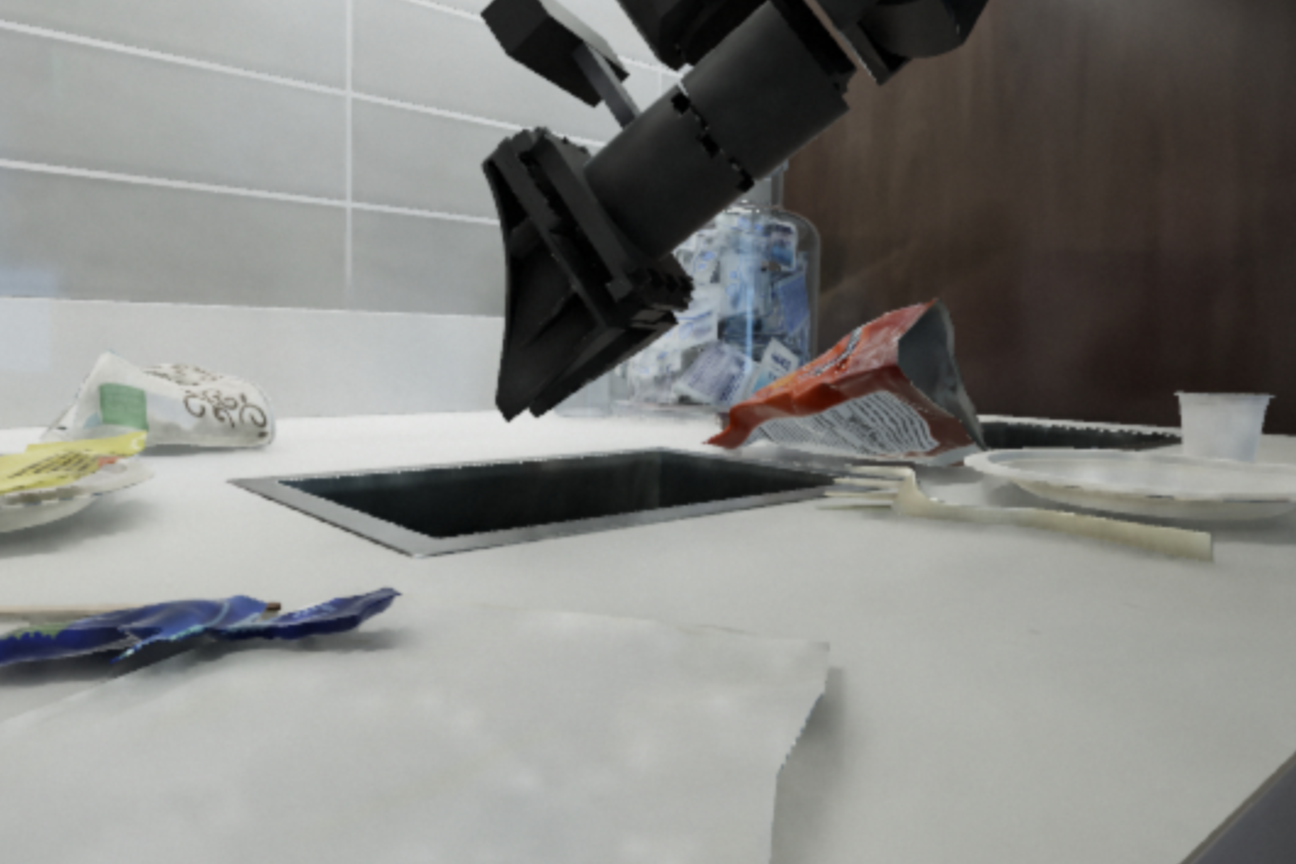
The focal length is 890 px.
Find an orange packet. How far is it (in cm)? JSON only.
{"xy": [894, 369], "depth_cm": 47.0}
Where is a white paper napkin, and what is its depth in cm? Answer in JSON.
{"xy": [591, 833], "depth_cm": 11.2}
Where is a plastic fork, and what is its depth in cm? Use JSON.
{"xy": [1138, 538], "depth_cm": 30.2}
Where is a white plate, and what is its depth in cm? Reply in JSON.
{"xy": [1053, 479], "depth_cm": 36.3}
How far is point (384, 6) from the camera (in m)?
0.85
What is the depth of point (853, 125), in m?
1.11
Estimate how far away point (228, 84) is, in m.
0.77
